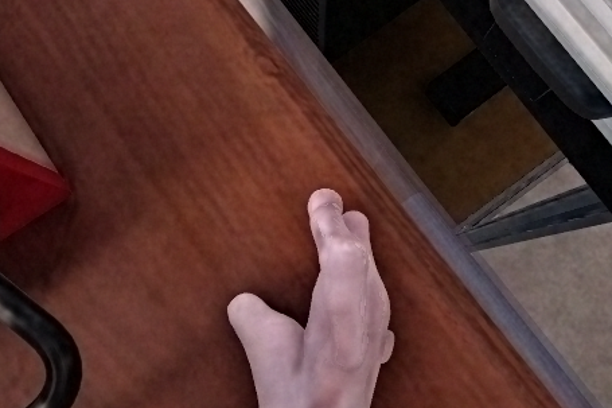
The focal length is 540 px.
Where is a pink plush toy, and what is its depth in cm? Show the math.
Location: (340, 338)
Edge pixels: (248, 361), (389, 331)
Apparent size = sqrt((389 - 248)^2 + (361 - 331)^2) = 144 px
True size: about 4.1 cm
Depth = focal length * true size / apparent size = 540 * 4.1 / 144 = 15.4 cm
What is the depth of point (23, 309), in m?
0.13
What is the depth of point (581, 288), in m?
0.82
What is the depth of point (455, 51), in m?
0.71
